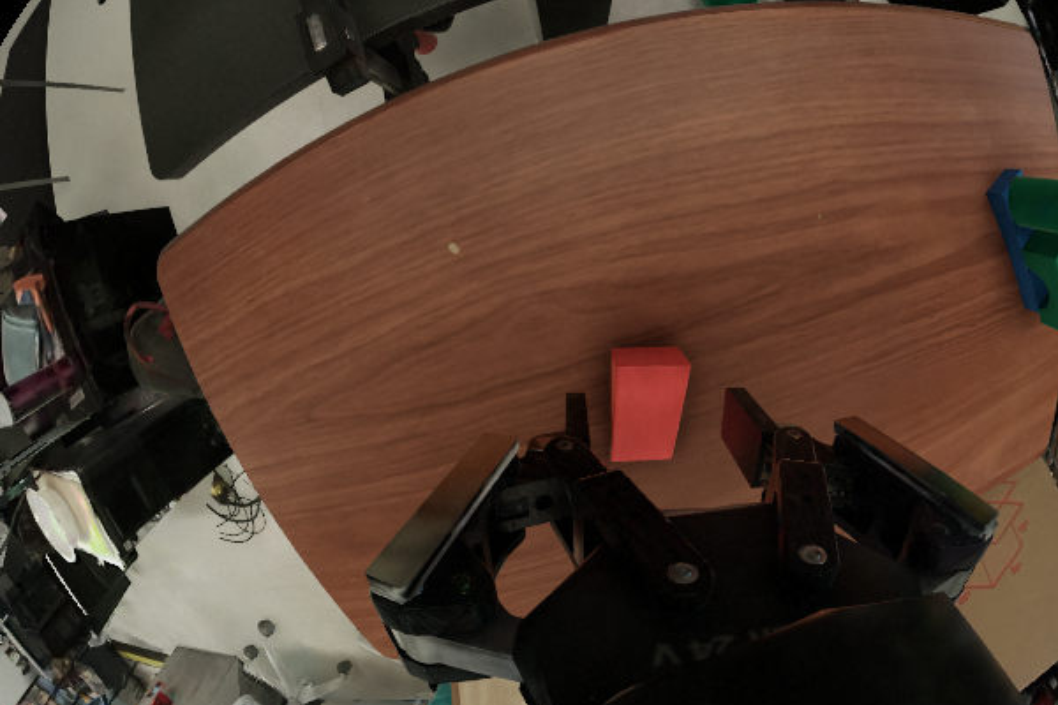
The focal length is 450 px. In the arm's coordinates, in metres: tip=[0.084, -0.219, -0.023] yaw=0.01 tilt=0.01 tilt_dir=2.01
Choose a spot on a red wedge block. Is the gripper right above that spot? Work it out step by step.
Red wedge block: pixel (642, 371)
Where the gripper would land: (647, 391)
Offset right in the picture ~ -0.003 m
Offset up in the picture ~ 0.011 m
Picture right, in the arm's axes = (cos(yaw), sin(yaw)) = (cos(0.01), sin(0.01)) = (1.000, 0.010)
Picture up, in the arm's axes = (-sin(yaw), cos(yaw)) = (-0.010, 1.000)
Move = offset right * picture right + offset up * picture up = -0.003 * (1.000, 0.010) + 0.011 * (-0.010, 1.000) = (-0.003, 0.011) m
Goal = tip + move = (0.084, -0.219) + (-0.003, 0.011) = (0.081, -0.208) m
Distance to move = sqrt((-0.003)**2 + 0.011**2) = 0.011 m
Lined up (within 0.02 m)? 0.011 < 0.02, so yes
